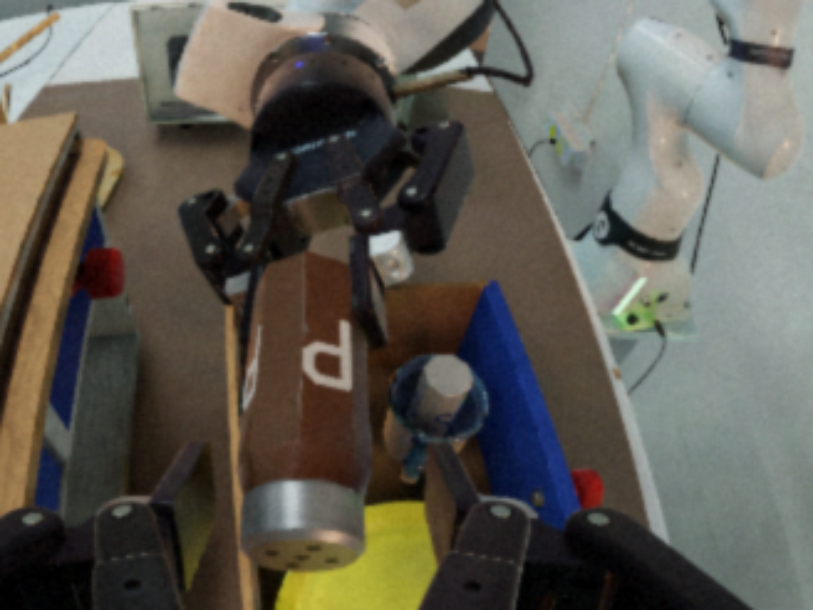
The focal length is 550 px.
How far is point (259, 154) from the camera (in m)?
0.253
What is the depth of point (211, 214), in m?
0.236
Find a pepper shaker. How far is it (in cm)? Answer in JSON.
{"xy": [288, 499], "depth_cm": 12.6}
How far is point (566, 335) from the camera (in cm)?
54.9
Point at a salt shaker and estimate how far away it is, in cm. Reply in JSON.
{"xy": [425, 407], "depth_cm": 39.7}
